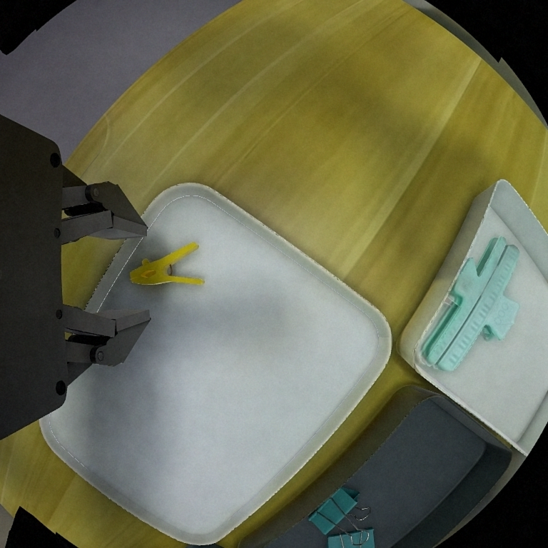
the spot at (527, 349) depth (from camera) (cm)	21.3
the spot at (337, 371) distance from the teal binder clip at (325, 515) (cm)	15.2
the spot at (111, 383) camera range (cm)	20.0
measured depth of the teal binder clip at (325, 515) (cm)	19.1
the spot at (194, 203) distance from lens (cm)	20.7
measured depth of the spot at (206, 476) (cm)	19.9
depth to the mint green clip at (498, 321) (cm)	19.4
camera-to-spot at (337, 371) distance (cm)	20.6
